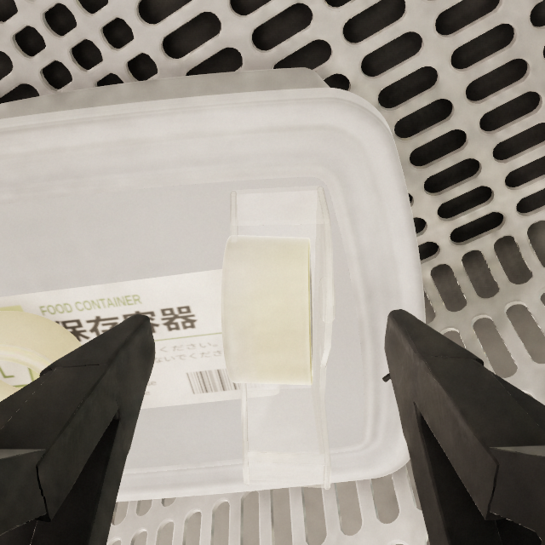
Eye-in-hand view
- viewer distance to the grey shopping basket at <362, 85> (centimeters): 23.5
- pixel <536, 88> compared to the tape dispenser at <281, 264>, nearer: tape dispenser at <281, 264>
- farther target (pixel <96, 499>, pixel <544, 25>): pixel <544, 25>
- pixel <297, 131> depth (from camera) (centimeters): 15.9
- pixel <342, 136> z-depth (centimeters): 15.9
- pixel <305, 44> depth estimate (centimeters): 22.7
